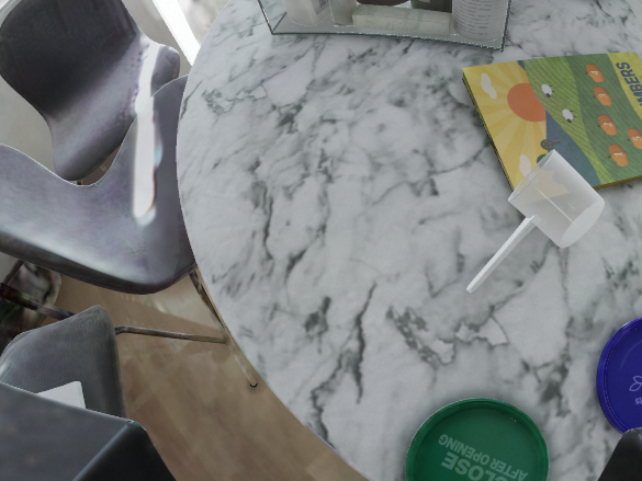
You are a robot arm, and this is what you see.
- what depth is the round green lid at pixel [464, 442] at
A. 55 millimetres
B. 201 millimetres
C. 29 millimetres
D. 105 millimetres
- B. 201 millimetres
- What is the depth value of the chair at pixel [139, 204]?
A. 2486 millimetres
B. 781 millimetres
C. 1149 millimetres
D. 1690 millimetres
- B. 781 millimetres
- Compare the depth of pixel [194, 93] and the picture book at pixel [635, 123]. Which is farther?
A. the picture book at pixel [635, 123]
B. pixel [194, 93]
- B. pixel [194, 93]
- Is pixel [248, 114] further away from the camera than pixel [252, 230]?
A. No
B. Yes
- B. Yes
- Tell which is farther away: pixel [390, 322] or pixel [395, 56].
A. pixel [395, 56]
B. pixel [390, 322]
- A. pixel [395, 56]
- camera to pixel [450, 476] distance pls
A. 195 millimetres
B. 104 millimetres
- A. 195 millimetres
